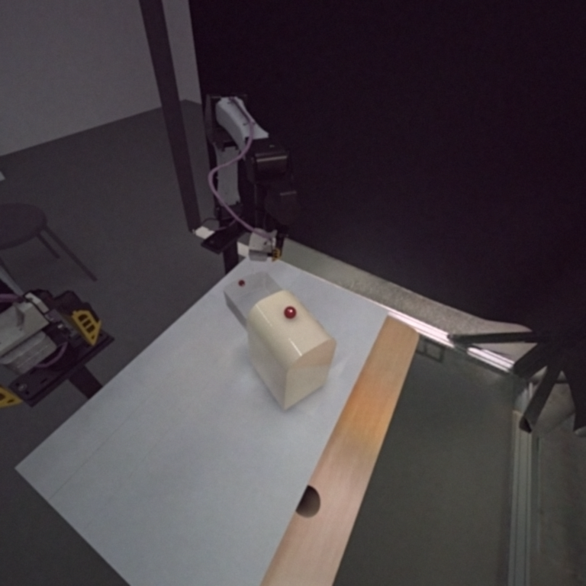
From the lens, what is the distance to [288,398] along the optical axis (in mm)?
646

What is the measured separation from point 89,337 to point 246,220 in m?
0.81

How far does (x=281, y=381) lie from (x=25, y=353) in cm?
41.0

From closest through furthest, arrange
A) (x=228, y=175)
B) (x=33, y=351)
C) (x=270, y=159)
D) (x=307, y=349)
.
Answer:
(x=33, y=351), (x=307, y=349), (x=270, y=159), (x=228, y=175)

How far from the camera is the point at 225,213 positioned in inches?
38.59

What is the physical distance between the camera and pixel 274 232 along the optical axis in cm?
70.5

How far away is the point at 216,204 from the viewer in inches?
39.44

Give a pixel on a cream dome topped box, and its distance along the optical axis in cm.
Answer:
(257, 300), 77.1 cm

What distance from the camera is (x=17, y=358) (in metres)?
0.29

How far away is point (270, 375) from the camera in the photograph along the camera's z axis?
2.152ft

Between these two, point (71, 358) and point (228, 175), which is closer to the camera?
point (71, 358)

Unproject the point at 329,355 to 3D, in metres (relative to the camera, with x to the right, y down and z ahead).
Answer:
(0.075, 0.131, 0.632)

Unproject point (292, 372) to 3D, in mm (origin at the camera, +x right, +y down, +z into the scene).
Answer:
(-1, 150, 573)

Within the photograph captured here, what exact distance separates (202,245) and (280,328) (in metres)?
0.59

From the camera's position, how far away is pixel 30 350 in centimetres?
30.3

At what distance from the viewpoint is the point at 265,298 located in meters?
0.64

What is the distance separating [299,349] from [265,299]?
0.453ft
